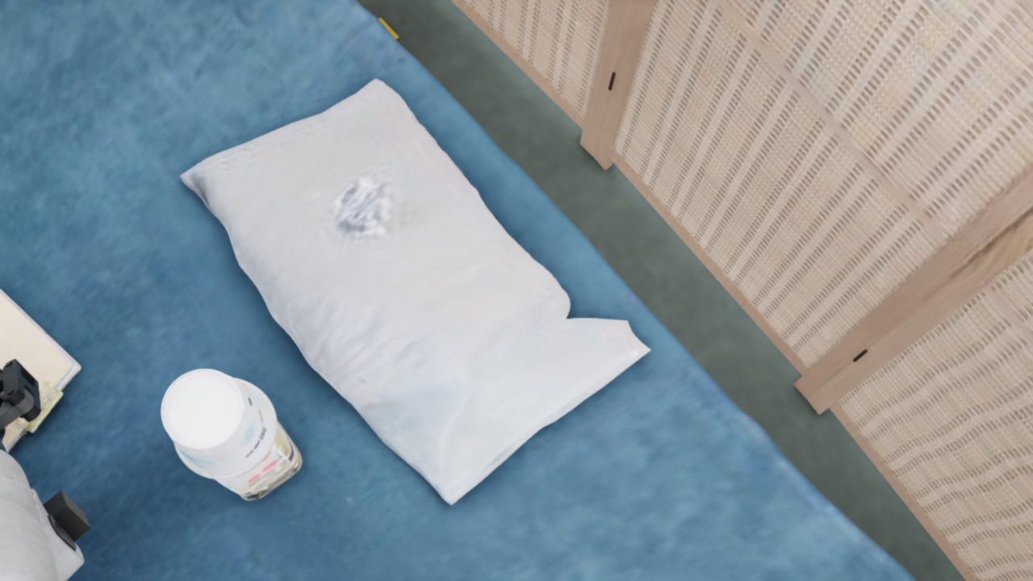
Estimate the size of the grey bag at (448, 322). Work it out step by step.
True size ≈ 35.2 cm
Edge pixels: (268, 133), (547, 425)
Apparent size = √((547 - 268)² + (425 - 133)²) = 404 px
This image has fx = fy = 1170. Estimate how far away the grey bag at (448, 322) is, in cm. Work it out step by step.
Distance = focal length × true size / apparent size = 1170 × 35.2 / 404 = 101.9 cm
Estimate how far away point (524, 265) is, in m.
0.983
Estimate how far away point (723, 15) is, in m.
1.306
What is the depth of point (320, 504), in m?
0.944
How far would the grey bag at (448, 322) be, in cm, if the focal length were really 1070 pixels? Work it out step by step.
Distance = focal length × true size / apparent size = 1070 × 35.2 / 404 = 93.2 cm
